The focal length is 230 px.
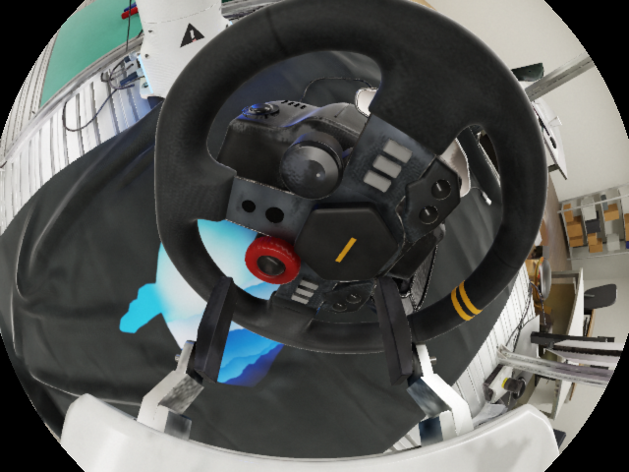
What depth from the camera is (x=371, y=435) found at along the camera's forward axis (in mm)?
288

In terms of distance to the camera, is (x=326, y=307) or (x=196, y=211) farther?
(x=326, y=307)

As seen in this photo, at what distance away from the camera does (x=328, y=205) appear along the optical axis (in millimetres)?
127

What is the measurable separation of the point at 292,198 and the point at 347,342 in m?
0.15

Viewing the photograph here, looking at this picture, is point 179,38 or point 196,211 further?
point 179,38

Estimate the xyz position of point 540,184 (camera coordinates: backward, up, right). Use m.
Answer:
(-0.075, 0.027, 0.119)

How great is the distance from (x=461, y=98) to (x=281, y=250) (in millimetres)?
128

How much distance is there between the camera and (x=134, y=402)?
0.623 feet

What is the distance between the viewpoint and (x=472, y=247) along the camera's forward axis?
1.275 feet

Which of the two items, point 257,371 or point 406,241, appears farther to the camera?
point 257,371

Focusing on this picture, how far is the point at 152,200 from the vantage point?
0.817 ft

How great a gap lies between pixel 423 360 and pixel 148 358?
0.33m

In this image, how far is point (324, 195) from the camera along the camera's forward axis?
0.12 m

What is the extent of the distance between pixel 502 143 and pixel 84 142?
525 mm

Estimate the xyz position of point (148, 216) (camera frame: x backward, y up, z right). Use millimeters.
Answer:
(-246, 26, -221)

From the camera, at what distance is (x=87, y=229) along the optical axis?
213 millimetres

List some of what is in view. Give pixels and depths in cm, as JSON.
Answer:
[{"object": "screen", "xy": [530, 335], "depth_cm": 45.6}, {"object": "emergency stop button", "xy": [496, 383], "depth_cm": 34.9}]

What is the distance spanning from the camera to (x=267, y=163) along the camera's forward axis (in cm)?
18.8
